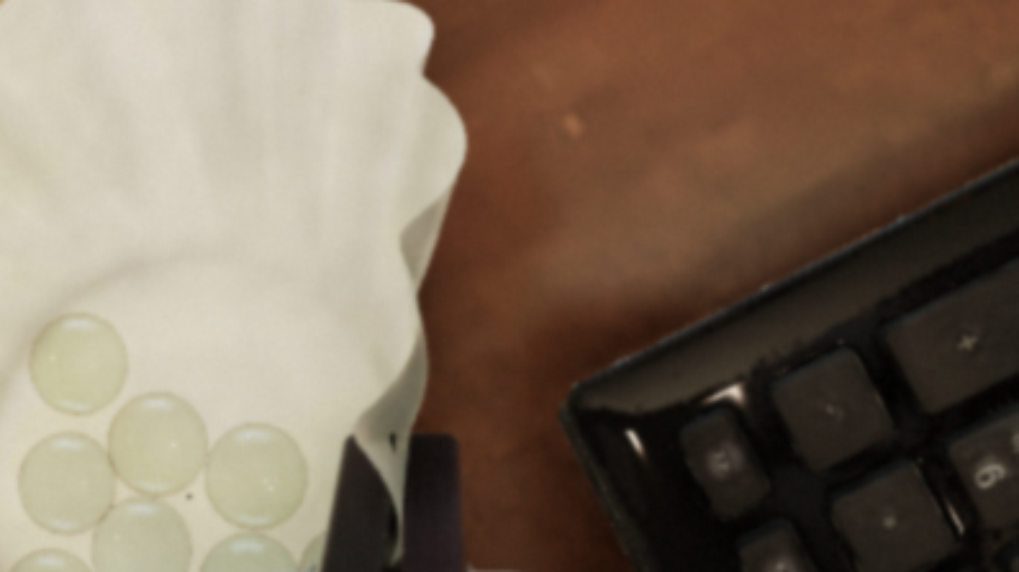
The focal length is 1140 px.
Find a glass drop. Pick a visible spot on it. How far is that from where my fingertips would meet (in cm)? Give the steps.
Where the fingertips would meet: at (403, 493), depth ≈ 15.3 cm
Glass drop: at (252, 473), depth ≈ 18.8 cm
Forward = object depth - fingertip depth = 18.8 - 15.3 = 3.5 cm
Right of the fingertips ≈ -2.7 cm
Down from the fingertips ≈ 0.3 cm
Straight-line distance = √(forward² + right² + down²) = √(3.5² + (-2.7)² + 0.3²) = 4.4 cm
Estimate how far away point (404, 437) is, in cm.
15.5
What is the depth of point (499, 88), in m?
0.207
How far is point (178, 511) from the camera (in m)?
0.203
